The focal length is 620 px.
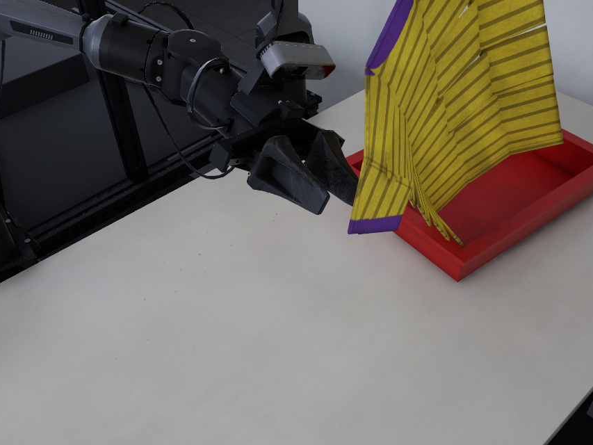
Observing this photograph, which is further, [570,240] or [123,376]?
[570,240]

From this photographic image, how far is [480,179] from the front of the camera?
3.496 feet

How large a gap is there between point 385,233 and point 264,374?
313 millimetres

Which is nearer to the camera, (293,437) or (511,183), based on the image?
(293,437)

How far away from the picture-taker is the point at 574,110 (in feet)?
4.01

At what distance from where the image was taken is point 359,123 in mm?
1218

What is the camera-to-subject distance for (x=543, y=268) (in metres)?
0.91

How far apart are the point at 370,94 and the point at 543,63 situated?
0.32 meters

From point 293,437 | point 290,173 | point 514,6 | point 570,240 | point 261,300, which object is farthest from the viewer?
point 570,240

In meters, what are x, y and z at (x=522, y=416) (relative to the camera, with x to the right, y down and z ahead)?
(0.270, 0.233, 0.739)

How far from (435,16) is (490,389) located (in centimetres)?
45.4

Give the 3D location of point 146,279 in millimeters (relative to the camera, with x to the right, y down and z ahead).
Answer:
(-224, 86, 932)

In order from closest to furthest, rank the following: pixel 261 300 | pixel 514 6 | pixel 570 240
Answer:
1. pixel 514 6
2. pixel 261 300
3. pixel 570 240

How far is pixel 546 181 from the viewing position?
3.463 feet

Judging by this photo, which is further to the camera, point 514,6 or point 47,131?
point 47,131

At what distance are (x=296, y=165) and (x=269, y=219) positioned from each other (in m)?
0.49

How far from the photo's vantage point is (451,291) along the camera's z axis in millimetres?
888

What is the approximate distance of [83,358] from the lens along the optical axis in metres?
0.83

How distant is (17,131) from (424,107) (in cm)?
91.1

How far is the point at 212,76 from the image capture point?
1.971 ft

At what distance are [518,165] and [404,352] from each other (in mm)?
461

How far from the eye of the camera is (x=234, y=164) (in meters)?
0.53

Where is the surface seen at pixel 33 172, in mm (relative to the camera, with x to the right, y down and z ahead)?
(-483, -91, 1152)
